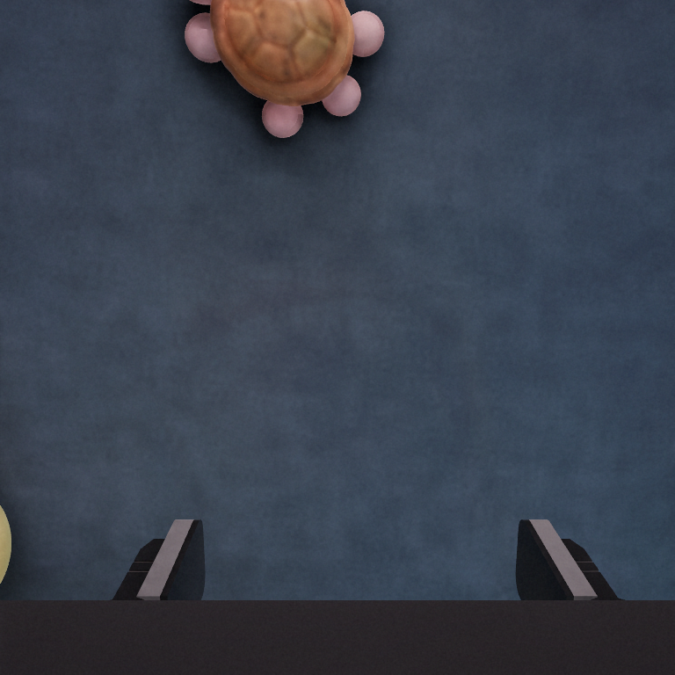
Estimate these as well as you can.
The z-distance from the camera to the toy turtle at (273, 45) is 0.227 m.
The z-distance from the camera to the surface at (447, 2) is 0.250 m.
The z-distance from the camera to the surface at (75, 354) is 0.278 m.
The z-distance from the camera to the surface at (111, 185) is 0.263 m.
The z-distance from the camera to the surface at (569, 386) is 0.284 m.
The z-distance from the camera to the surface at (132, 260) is 0.269 m.
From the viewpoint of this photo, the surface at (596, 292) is 0.275 m away.
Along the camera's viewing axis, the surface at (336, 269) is 0.271 m out.
